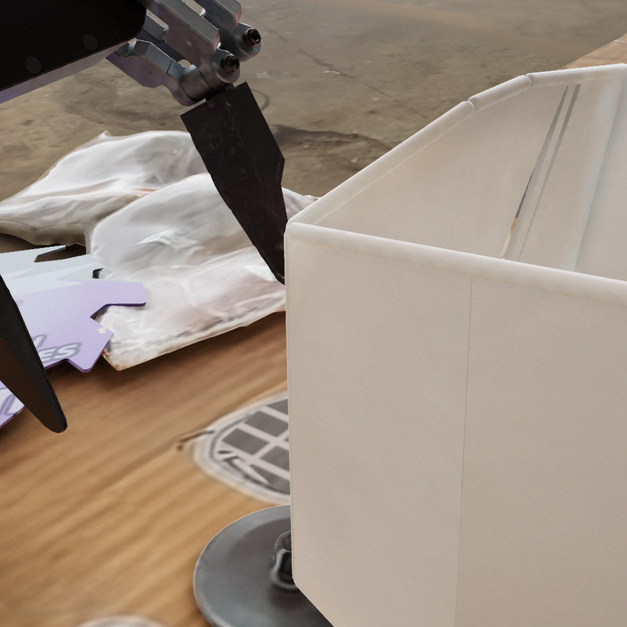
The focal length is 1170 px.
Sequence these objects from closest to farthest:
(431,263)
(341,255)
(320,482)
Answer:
1. (431,263)
2. (341,255)
3. (320,482)

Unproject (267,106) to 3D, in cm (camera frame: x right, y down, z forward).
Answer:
(-2.9, -13.2, 75.0)

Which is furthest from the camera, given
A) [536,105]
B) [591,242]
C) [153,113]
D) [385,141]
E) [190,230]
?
[153,113]

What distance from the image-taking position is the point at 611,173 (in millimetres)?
353

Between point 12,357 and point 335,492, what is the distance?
8.8cm

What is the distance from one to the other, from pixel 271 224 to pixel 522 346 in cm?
16.9

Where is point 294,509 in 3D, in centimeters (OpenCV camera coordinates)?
(-0.5, 4.7, 28.2)

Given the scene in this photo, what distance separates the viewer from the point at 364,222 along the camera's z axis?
256mm

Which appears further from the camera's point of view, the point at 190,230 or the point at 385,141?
the point at 385,141

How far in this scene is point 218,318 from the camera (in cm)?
46.0

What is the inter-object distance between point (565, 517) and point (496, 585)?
2.8cm

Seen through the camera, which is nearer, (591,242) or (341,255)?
(341,255)

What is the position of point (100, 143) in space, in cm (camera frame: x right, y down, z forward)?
(-11.9, -9.5, 65.7)

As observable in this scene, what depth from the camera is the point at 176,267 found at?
0.508 metres

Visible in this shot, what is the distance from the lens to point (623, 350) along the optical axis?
0.175 metres

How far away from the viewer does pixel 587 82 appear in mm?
321

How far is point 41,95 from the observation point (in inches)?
31.41

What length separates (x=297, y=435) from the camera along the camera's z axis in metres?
0.266

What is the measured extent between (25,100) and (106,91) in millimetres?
55

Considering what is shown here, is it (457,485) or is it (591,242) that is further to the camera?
(591,242)

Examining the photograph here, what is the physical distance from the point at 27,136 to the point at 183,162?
0.549 ft

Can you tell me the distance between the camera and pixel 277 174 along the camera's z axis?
35.0cm
